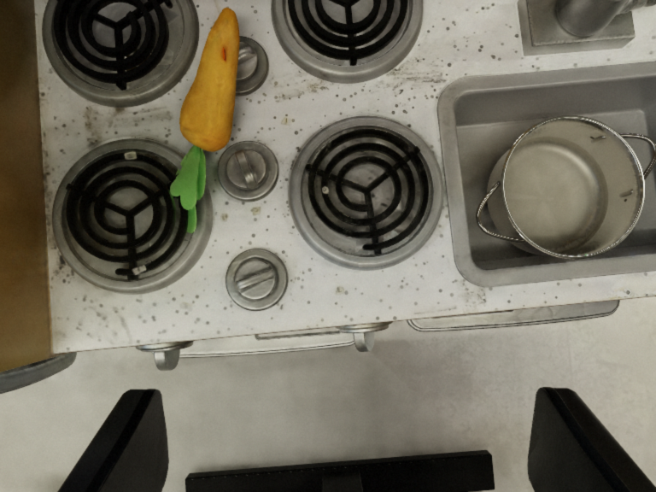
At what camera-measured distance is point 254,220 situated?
1.365 feet

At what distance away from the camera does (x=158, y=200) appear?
0.401m

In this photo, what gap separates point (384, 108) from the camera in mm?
424

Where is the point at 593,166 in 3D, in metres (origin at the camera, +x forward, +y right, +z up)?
(0.479, 0.266, 0.080)

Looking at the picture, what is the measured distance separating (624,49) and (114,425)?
50.6 cm

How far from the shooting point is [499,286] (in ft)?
1.357

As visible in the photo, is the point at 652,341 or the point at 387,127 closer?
the point at 387,127

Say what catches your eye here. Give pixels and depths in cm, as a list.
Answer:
- hob knob (248, 170): 39.8 cm
- oven knob (165, 363): 44.1 cm
- silver pot (581, 207): 48.4 cm

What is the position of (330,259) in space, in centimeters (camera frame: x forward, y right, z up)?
(40.6, 0.2, -1.1)

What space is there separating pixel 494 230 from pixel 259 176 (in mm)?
244

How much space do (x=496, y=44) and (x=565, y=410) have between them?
0.417m

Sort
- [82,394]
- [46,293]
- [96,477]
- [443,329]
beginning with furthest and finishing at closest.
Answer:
1. [82,394]
2. [443,329]
3. [46,293]
4. [96,477]

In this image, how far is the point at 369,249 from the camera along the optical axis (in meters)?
0.397

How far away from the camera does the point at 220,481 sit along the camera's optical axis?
3.005 ft

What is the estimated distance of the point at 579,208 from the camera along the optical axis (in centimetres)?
48.3

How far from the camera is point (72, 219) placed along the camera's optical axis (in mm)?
397

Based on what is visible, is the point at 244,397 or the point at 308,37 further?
the point at 244,397

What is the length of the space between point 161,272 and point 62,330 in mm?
101
